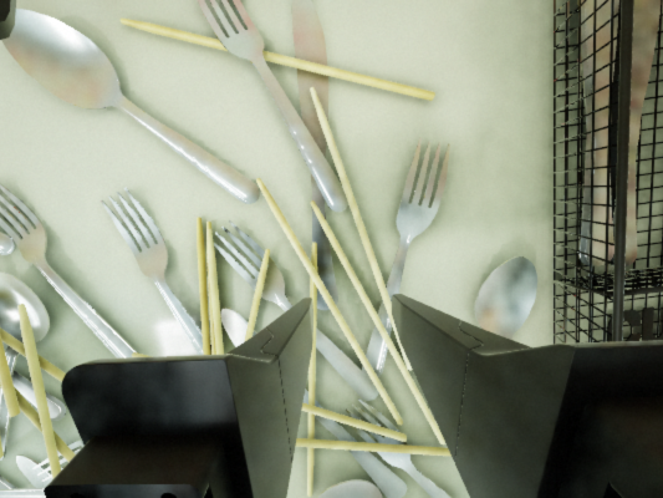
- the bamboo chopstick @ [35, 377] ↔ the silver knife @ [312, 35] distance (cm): 30.2
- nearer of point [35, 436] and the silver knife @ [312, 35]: silver knife @ [312, 35]
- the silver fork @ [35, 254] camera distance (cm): 15.2
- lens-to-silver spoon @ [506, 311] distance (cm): 17.9
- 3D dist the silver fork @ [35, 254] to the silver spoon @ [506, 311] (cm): 33.9
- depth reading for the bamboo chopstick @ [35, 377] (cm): 15.3
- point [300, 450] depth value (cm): 18.8
